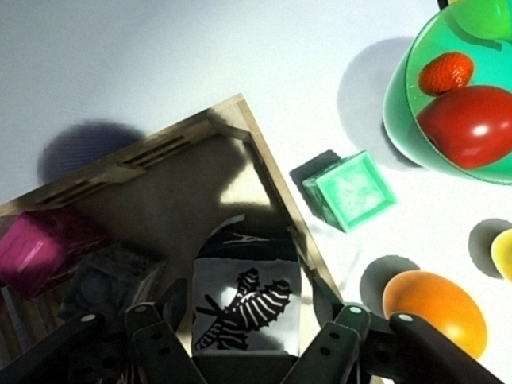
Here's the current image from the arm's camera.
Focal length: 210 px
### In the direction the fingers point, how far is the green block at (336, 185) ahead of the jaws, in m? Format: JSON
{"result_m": 0.033}

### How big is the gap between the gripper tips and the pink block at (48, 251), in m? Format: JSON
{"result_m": 0.181}

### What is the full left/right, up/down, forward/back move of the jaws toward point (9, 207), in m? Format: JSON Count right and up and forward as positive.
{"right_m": -0.215, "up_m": 0.052, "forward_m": 0.035}

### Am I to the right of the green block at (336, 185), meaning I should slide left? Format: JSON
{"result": false}

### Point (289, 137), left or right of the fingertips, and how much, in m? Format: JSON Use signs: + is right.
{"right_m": 0.042}

